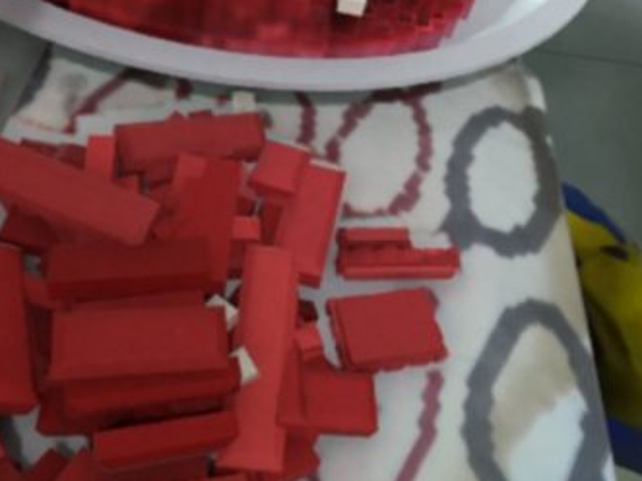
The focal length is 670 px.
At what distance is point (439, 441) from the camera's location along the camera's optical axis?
0.186m

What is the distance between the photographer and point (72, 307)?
0.171 m

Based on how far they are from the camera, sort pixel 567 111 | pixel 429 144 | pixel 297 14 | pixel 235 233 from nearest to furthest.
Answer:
1. pixel 235 233
2. pixel 297 14
3. pixel 429 144
4. pixel 567 111

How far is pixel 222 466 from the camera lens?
6.38 inches

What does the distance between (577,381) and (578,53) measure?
64.76 inches

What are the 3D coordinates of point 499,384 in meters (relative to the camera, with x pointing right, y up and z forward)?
(0.054, -0.044, 0.199)

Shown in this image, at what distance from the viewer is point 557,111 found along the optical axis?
1512mm

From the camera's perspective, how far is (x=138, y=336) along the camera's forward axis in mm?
162

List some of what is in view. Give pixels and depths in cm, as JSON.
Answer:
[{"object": "red brick", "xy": [33, 200], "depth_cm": 19.2}]

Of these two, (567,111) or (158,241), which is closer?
(158,241)

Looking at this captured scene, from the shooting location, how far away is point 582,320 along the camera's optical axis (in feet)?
0.714

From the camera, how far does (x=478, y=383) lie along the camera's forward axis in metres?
0.199

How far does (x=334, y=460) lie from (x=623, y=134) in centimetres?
152.4

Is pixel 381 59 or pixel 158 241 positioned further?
pixel 381 59

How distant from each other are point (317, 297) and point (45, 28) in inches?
4.99

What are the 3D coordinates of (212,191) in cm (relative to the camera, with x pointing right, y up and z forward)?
(-3.3, 1.5, 20.3)

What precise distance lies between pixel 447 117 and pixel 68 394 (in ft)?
0.576

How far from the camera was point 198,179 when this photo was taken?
0.206 metres
